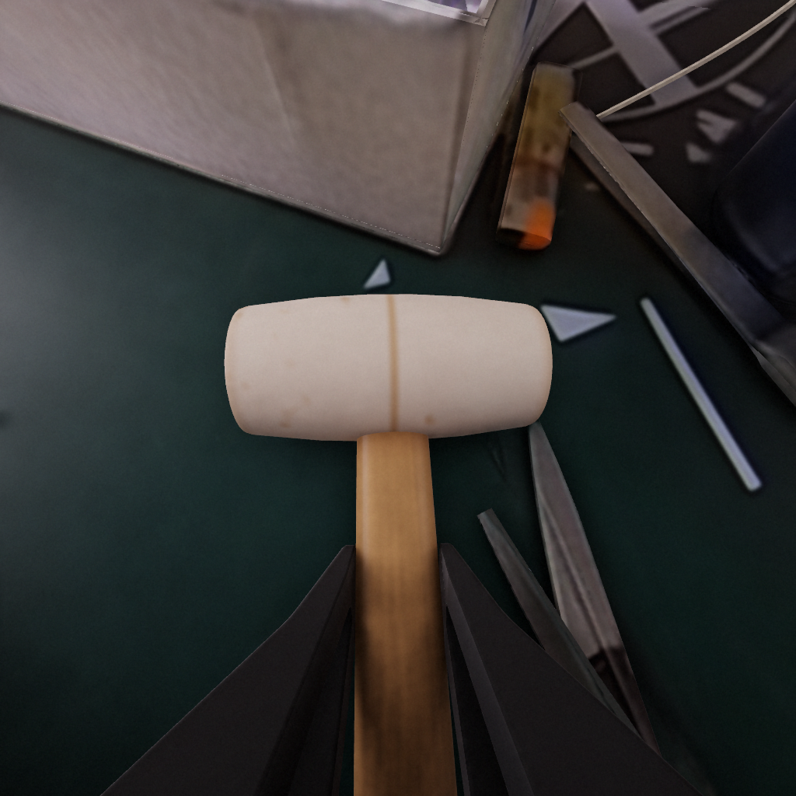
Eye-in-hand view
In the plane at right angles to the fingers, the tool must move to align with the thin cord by twelve centimetres to the right and fifteen centimetres up.
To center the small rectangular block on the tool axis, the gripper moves five centimetres to the right and eleven centimetres up.
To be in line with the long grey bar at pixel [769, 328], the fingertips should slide fourteen centimetres to the right.
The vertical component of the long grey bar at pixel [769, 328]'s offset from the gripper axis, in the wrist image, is five centimetres up.
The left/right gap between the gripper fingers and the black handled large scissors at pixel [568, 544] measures six centimetres to the right.
